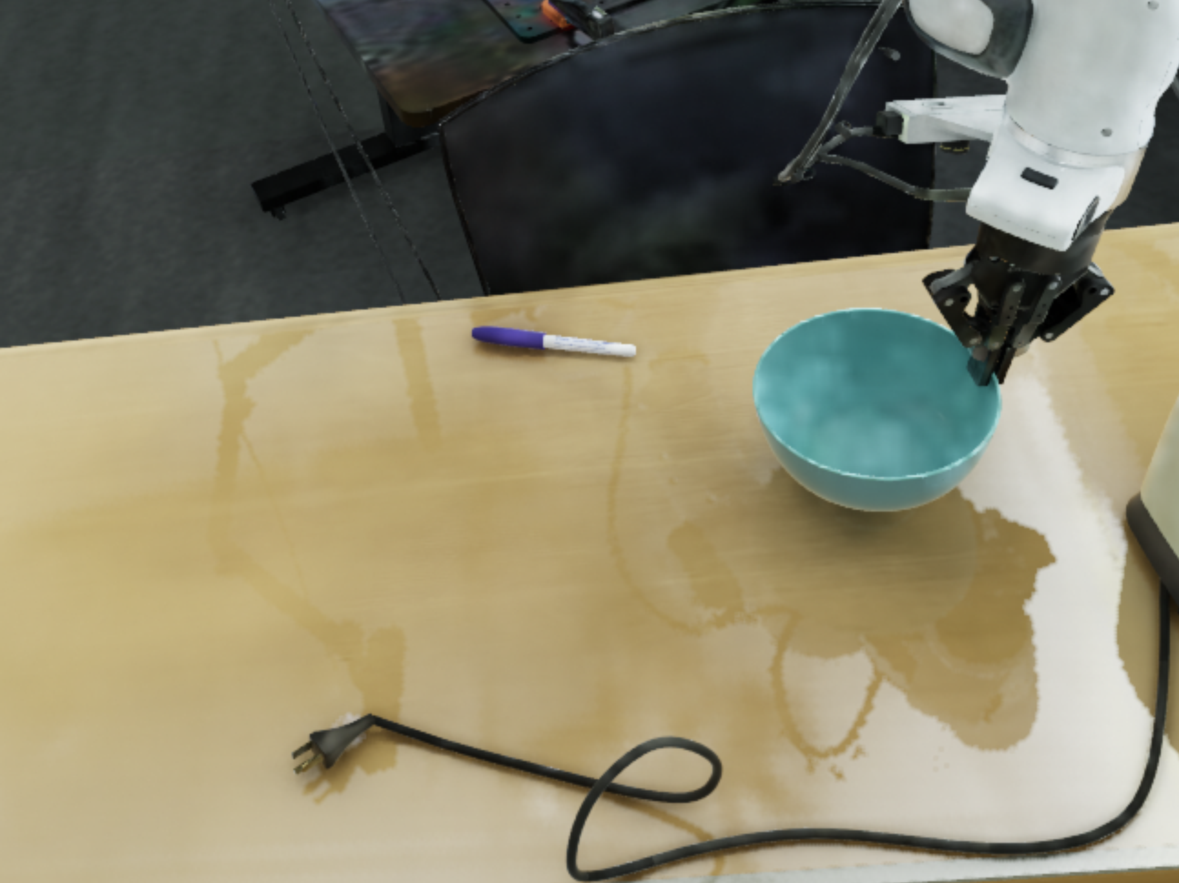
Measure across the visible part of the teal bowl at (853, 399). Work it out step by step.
True span ~ 17.2 cm
Edge pixels: (793, 326), (954, 486)
Apparent span = sqrt((954 - 793)**2 + (486 - 326)**2) = 227 px
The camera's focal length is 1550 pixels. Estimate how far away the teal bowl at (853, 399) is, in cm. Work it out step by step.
Depth = focal length * true span / apparent span = 1550 * 17.2 / 227 = 117.4 cm
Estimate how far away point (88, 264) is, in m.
2.75
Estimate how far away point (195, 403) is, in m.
1.33
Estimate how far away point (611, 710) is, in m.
1.06
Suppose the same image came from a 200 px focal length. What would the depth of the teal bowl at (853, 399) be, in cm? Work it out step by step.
Depth = focal length * true span / apparent span = 200 * 17.2 / 227 = 15.2 cm
